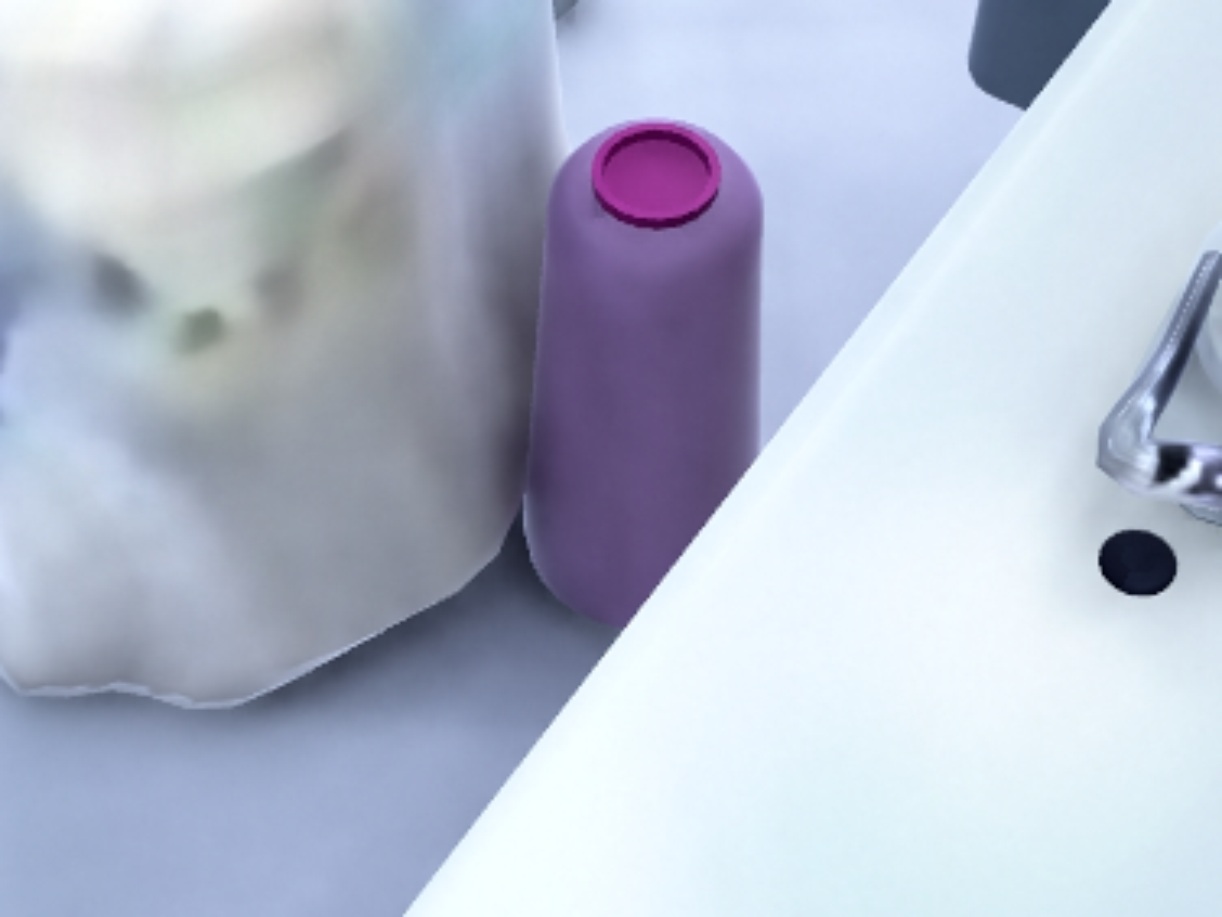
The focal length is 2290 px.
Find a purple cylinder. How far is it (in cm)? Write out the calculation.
Location: (632, 271)
Opposite edges: (536, 364), (760, 381)
Apparent size = sqrt((760 - 536)**2 + (381 - 364)**2) = 225 px
Actual size ~ 4.9 cm
Depth = focal length * actual size / apparent size = 2290 * 4.9 / 225 = 49.9 cm
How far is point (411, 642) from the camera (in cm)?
56.1
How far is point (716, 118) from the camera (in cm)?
64.7
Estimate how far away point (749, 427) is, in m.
0.511
